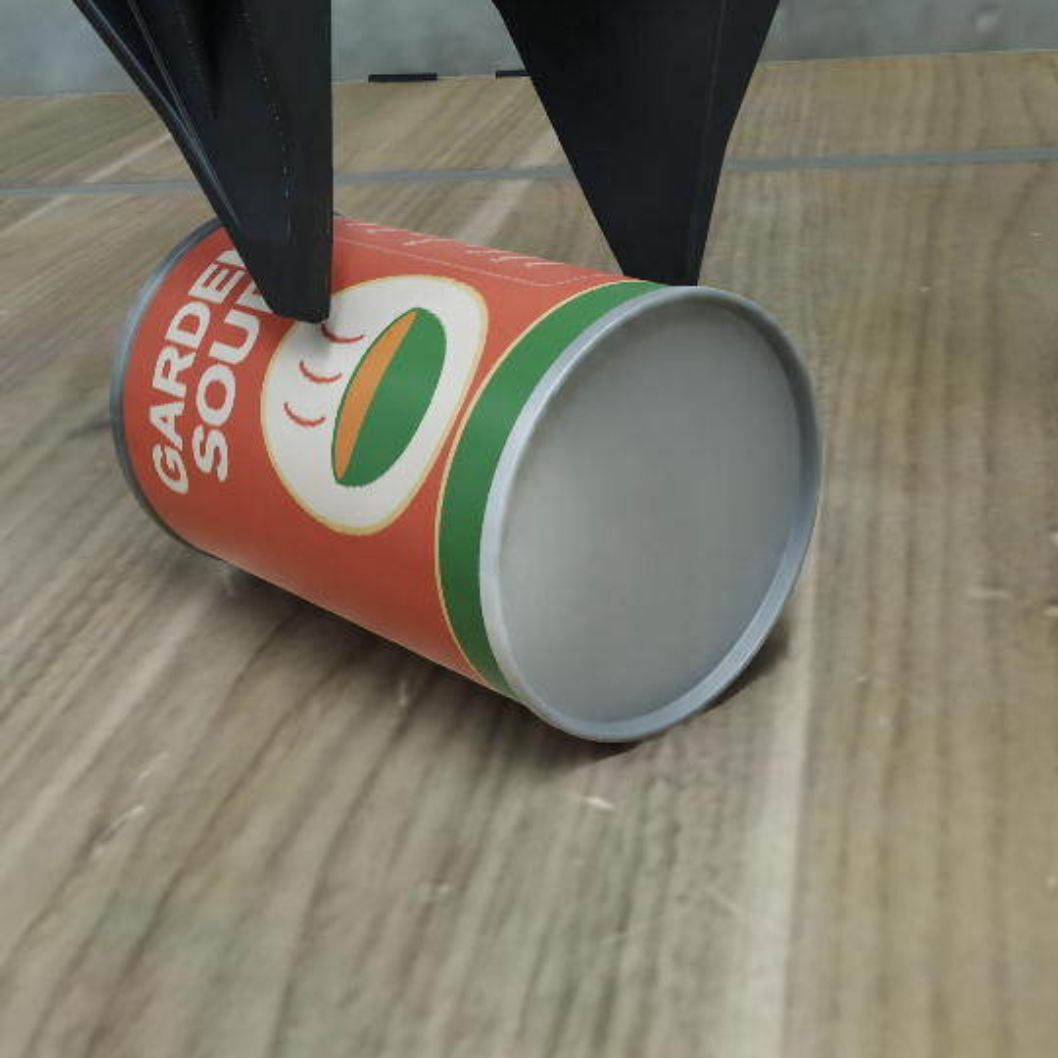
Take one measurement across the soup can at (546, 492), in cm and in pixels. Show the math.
Actual span ≈ 12.0 cm
Endpoints: (110, 404), (809, 546)
Apparent span = √((809 − 110)² + (546 − 404)²) = 713 px
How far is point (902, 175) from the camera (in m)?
0.609
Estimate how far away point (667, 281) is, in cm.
31.9
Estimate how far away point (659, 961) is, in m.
0.225
